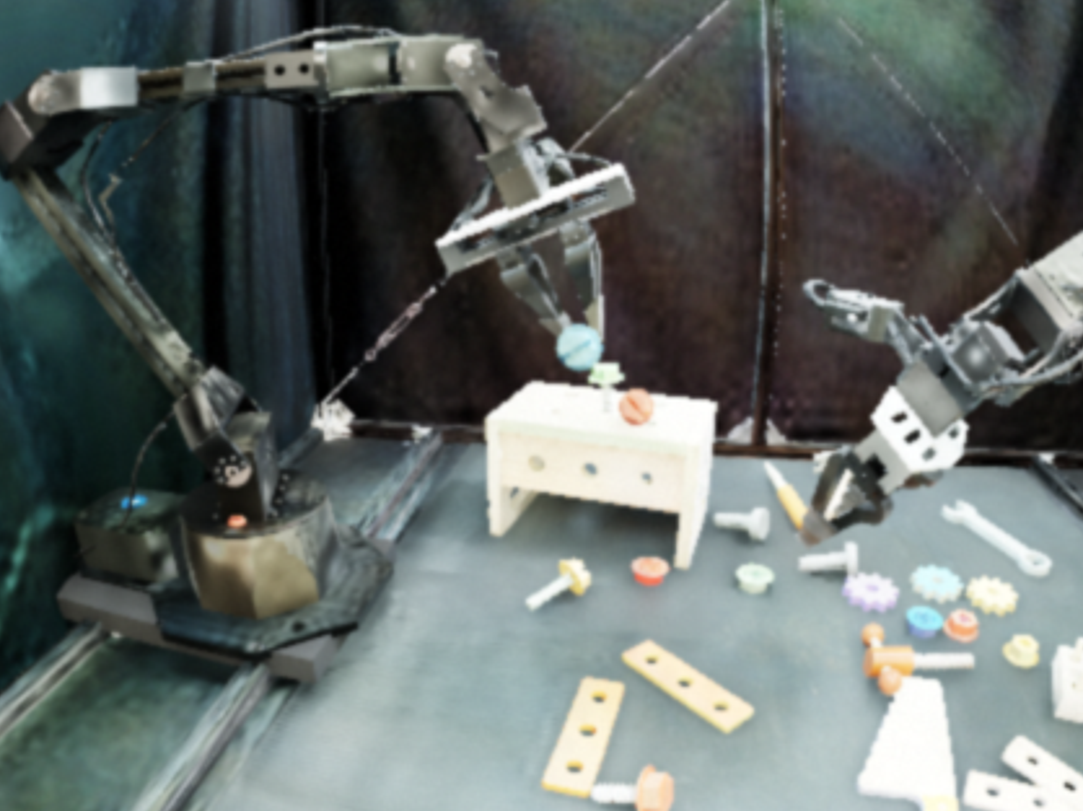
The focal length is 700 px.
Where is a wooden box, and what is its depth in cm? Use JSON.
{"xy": [524, 431], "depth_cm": 65.7}
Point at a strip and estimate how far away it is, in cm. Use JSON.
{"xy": [581, 757], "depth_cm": 40.5}
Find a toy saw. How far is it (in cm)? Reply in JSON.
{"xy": [897, 750], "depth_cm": 36.2}
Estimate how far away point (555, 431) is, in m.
0.642
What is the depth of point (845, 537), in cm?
64.5
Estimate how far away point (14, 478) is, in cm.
48.4
